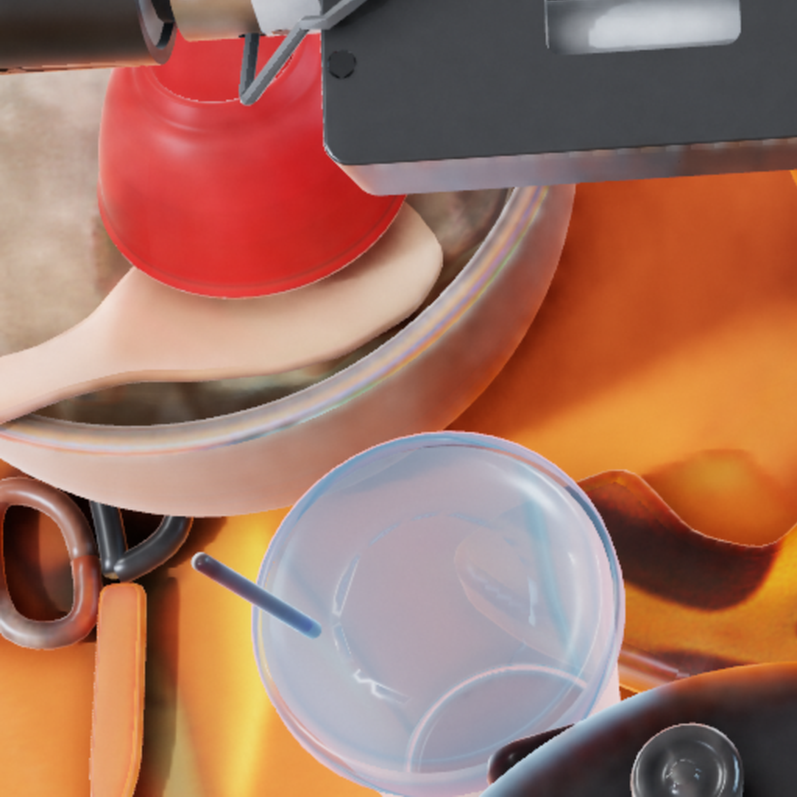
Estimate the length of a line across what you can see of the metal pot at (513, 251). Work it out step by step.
Real size ≈ 14.8 cm
Opposite edges: (78, 495), (551, 278)
Size in the image = √((551 - 78)² + (495 - 278)²) = 520 px
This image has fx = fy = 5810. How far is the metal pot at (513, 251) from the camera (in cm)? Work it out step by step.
Depth = focal length · real size / size in the image = 5810 · 14.8 / 520 = 165.4 cm
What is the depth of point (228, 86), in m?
1.594
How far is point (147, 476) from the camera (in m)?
1.631
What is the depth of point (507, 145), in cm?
107.3
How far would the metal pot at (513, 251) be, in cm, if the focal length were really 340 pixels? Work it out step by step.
Depth = focal length · real size / size in the image = 340 · 14.8 / 520 = 9.7 cm
